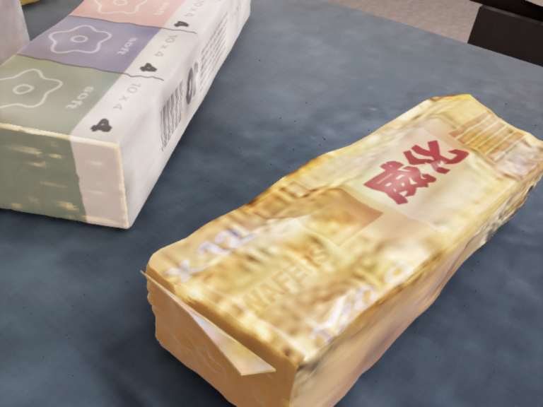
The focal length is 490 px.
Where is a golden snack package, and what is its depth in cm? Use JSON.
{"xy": [319, 273], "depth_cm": 14.9}
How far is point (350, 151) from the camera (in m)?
0.202
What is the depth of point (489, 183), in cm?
18.9
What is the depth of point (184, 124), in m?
0.277
